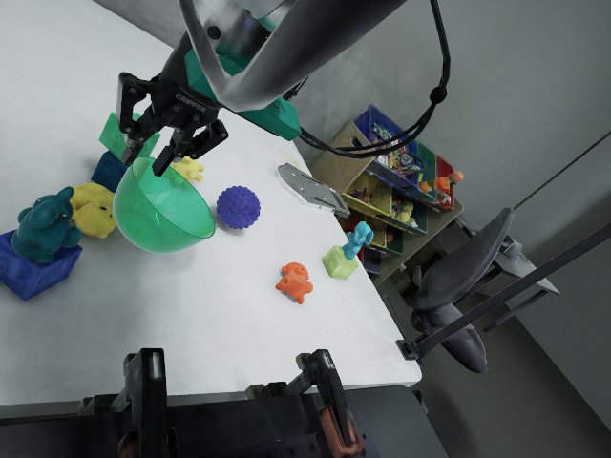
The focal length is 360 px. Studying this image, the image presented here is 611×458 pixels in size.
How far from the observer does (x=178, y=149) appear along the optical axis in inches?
17.48

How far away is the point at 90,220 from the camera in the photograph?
1.532ft

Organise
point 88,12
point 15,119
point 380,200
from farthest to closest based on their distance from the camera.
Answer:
point 380,200 → point 88,12 → point 15,119

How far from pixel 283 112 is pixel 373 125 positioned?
1362 mm

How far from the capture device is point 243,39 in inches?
13.70

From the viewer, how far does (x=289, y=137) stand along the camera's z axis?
1.311 feet

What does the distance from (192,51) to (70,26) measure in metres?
0.827

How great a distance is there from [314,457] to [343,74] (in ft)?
5.406

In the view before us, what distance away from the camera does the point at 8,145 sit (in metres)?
0.509

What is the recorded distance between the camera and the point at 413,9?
5.135ft

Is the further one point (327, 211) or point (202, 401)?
point (327, 211)

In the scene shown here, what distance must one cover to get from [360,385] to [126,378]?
461 millimetres

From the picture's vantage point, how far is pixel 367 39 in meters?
1.592

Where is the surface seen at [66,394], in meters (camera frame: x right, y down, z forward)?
(-0.230, 0.159, 0.345)

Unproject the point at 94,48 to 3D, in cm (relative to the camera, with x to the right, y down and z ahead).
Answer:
(-52.0, -44.7, 88.6)

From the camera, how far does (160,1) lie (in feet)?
3.785
